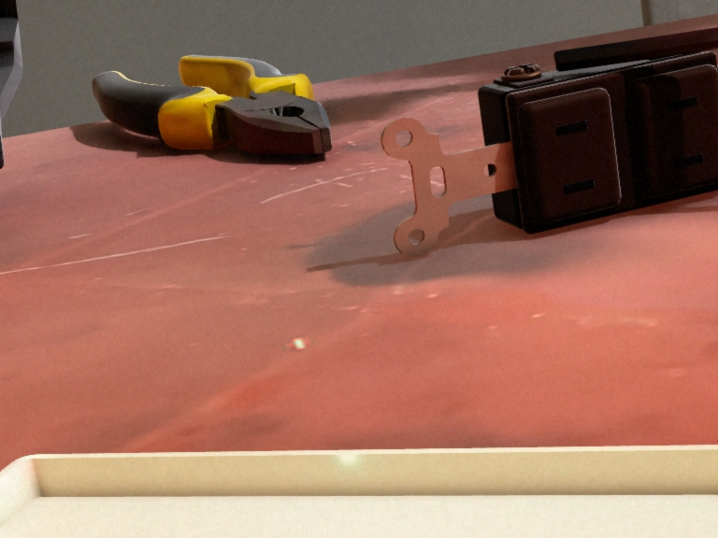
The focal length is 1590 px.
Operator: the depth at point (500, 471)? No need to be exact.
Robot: It's about 20 centimetres away.
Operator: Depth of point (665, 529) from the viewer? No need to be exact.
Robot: The depth is 19 centimetres.
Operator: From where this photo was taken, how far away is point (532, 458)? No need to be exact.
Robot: That's 20 centimetres.
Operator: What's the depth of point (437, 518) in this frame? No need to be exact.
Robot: 20 centimetres from the camera.
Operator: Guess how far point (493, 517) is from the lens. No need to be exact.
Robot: 20 centimetres or so.
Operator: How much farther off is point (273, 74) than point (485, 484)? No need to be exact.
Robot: Point (273, 74) sits 32 centimetres further back.
